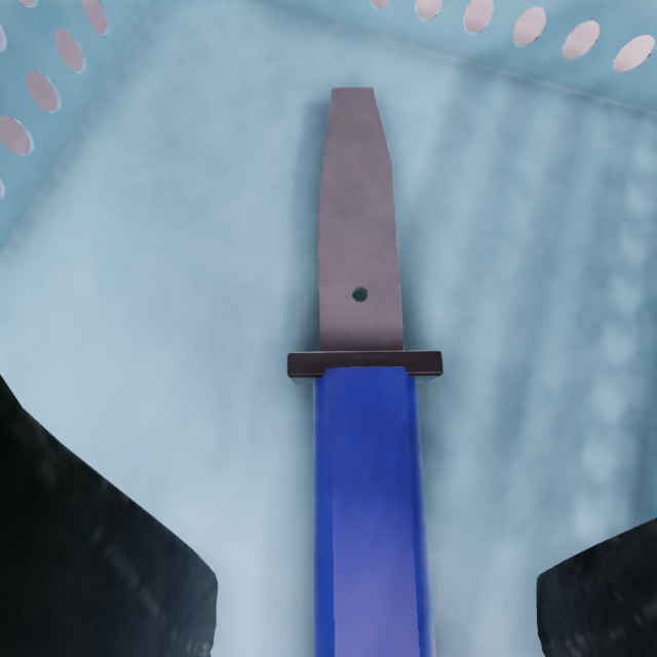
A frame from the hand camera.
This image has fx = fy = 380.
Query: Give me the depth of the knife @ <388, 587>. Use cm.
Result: Roughly 7 centimetres from the viewpoint.
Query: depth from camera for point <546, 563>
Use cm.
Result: About 9 centimetres.
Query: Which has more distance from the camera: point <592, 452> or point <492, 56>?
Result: Point <492, 56>, by depth.
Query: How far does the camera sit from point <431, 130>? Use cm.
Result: Maybe 12 centimetres.
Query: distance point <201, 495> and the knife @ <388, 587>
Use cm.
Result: Somewhere around 5 centimetres.
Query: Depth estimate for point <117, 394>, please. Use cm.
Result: That's 10 centimetres.
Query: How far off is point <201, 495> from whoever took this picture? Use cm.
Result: 9 centimetres from the camera.
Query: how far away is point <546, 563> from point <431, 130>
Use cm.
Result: About 13 centimetres, straight-line.
